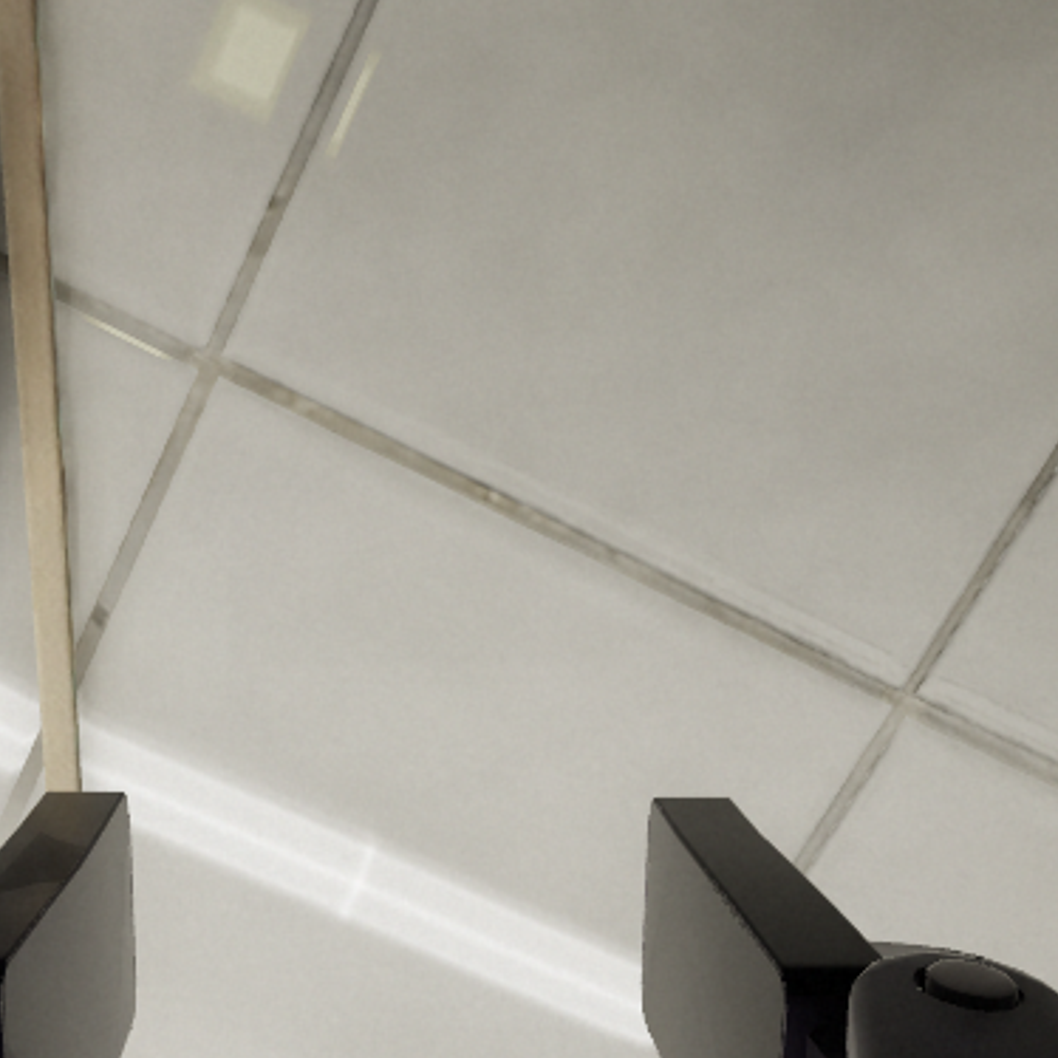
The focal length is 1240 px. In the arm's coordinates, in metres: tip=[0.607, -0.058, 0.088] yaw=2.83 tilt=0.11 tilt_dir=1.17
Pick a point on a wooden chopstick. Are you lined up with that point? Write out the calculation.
Wooden chopstick: pixel (26, 247)
Spot straight below the gripper: (392, 665)
Offset right in the picture ≈ -0.048 m
Offset up in the picture ≈ 0.058 m
Picture right, in the arm's axes = (cos(yaw), sin(yaw)) = (cos(2.83), sin(2.83)) = (-0.952, 0.307)
Picture up, in the arm's axes = (-sin(yaw), cos(yaw)) = (-0.307, -0.952)
Move = offset right × picture right + offset up × picture up = -0.048 × (-0.952, 0.307) + 0.058 × (-0.307, -0.952) = (0.028, -0.070) m
New position = tip + move = (0.607, -0.058) + (0.028, -0.070) = (0.635, -0.128) m
Length of the move = √(0.028² + (-0.070)²) = 0.075 m
Lined up (within 0.02 m)? 0.075 ≥ 0.02, so no
